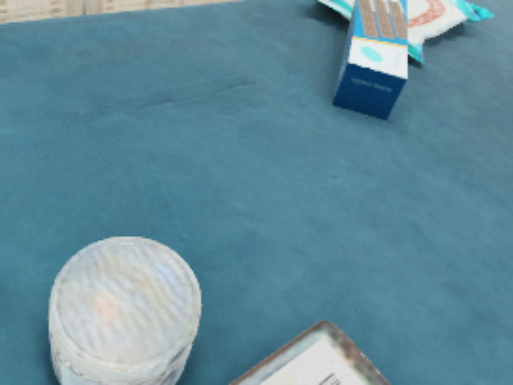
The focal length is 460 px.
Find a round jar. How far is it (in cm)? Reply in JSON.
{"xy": [162, 384], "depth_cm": 17.7}
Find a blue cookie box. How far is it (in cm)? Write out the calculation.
Location: (365, 89)
Edge pixels: (346, 37), (407, 51)
Span in the image = √((407 - 346)² + (51 - 37)²) = 63 px
Real span ≈ 5.5 cm
Depth = focal length · real span / span in the image = 460 · 5.5 / 63 = 40.2 cm
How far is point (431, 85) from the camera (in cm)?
47.4
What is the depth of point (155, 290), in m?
0.187
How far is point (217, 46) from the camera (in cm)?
45.7
